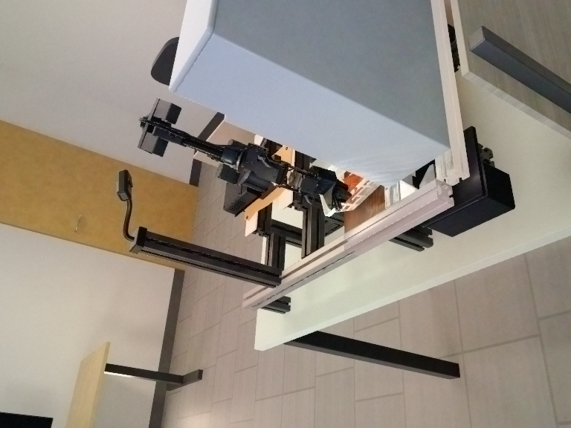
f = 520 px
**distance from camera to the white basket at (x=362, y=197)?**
1092 mm.

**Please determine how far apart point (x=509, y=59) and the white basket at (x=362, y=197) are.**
583 mm.

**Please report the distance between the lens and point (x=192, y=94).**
762 mm.

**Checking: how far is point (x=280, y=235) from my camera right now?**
1350 mm.

